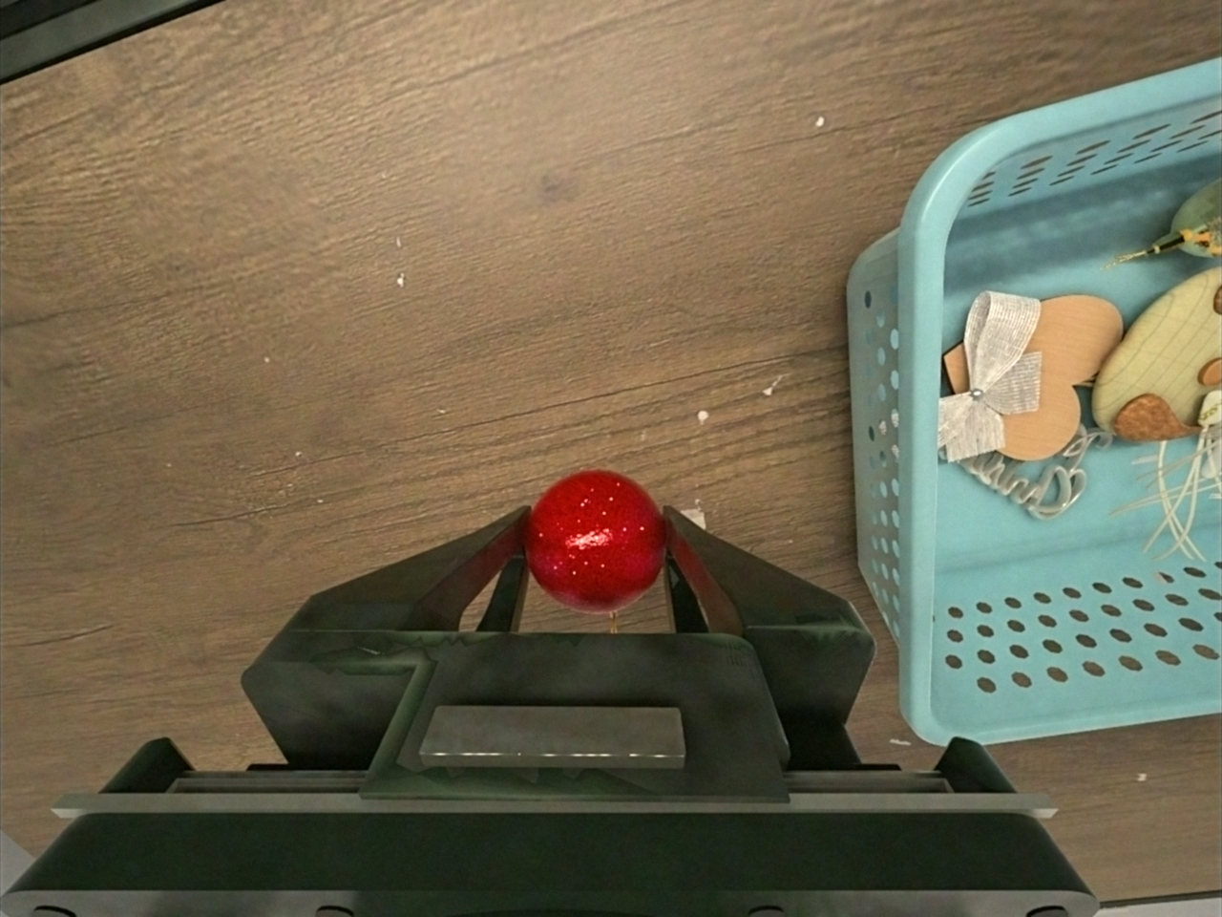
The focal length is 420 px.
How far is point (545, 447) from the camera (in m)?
0.220
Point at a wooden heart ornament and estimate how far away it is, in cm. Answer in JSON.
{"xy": [1075, 340], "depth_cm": 18.8}
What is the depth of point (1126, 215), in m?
0.176
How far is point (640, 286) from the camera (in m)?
0.191
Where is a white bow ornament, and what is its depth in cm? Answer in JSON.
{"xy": [1005, 391], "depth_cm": 19.0}
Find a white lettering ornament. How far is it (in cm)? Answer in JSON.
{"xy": [1007, 484], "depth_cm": 21.6}
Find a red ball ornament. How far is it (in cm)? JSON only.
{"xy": [579, 517], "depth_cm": 11.2}
